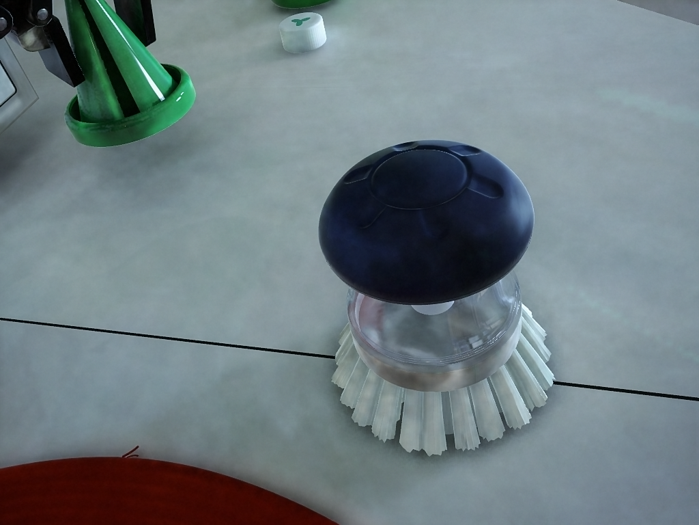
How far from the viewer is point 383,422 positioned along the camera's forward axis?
190 millimetres

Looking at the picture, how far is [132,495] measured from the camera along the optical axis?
0.194 m

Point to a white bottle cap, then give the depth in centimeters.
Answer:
[306,39], 41.2 centimeters

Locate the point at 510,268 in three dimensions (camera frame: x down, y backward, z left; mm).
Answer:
(2, -154, -40)

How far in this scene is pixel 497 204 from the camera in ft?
0.499

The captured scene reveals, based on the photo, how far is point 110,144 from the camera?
1.030 feet

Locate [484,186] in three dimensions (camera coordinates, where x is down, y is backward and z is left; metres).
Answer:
(-0.019, -0.156, -0.034)

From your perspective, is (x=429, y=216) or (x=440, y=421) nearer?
(x=429, y=216)

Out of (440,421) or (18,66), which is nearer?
(440,421)

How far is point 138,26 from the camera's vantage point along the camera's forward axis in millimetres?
320

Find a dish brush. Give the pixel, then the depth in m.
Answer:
(461, 227), 0.148 m

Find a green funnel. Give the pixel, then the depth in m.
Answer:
(131, 108), 0.315 m

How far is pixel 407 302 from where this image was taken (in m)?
0.152

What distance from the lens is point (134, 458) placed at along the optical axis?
0.673 ft

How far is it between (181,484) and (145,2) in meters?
0.237

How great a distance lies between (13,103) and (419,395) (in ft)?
1.026

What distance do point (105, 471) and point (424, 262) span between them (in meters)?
0.132

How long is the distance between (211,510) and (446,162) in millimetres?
124

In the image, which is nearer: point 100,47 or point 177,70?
point 100,47

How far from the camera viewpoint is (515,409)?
18.6cm
